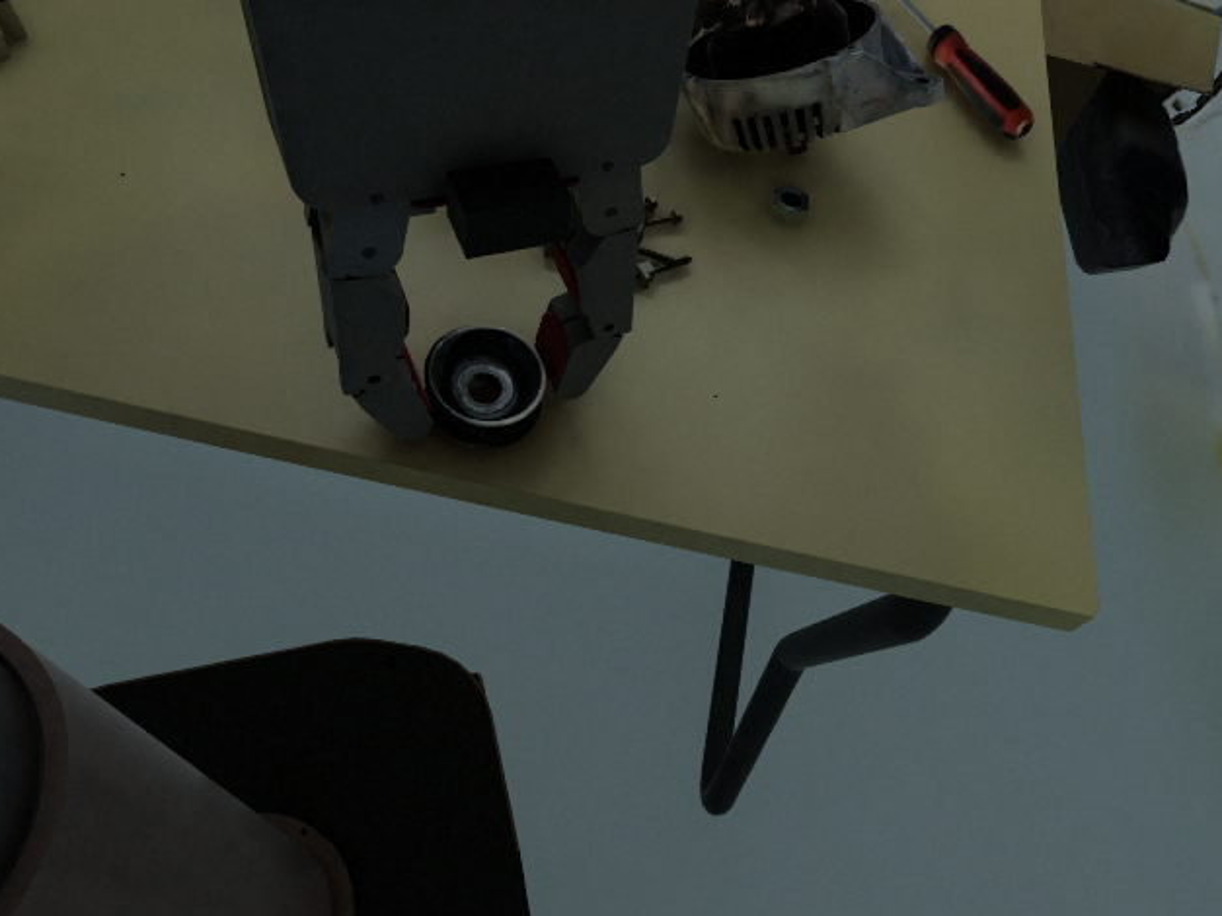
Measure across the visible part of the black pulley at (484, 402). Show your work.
True size: about 6.6 cm
Edges: (484, 323), (484, 447)
Size in pixels = 447 - 323 = 124 px
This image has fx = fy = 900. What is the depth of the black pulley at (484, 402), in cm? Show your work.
Distance = focal length * true size / size in pixels = 900 * 6.6 / 124 = 47.9 cm
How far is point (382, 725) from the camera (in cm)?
89.3
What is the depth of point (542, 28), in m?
0.297
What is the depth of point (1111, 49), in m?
1.037
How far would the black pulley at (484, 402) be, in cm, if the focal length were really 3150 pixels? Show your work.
Distance = focal length * true size / size in pixels = 3150 * 6.6 / 124 = 167.7 cm
